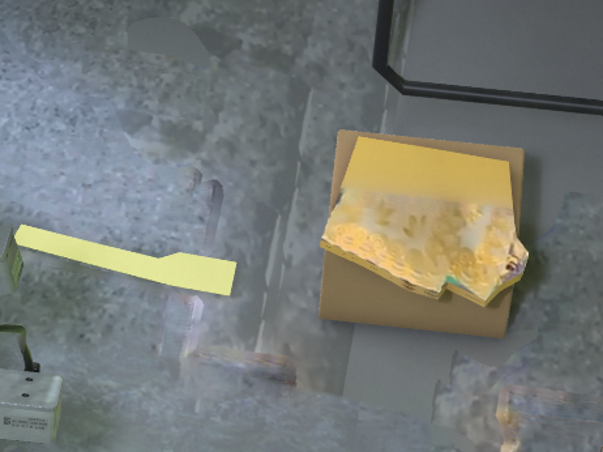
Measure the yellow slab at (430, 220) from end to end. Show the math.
Physical size ≈ 13.0 cm
Opposite edges: (334, 204), (516, 236)
Size in pixels = √((516 − 334)² + (236 − 204)²) = 185 px
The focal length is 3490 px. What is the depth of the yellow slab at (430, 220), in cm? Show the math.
Depth = focal length × physical size / size in pixels = 3490 × 13.0 / 185 = 245.2 cm
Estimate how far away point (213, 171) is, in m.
2.602
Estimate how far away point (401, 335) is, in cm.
251.1
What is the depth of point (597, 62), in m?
2.671
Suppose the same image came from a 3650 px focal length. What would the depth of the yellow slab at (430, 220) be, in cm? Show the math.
Depth = focal length × physical size / size in pixels = 3650 × 13.0 / 185 = 256.5 cm
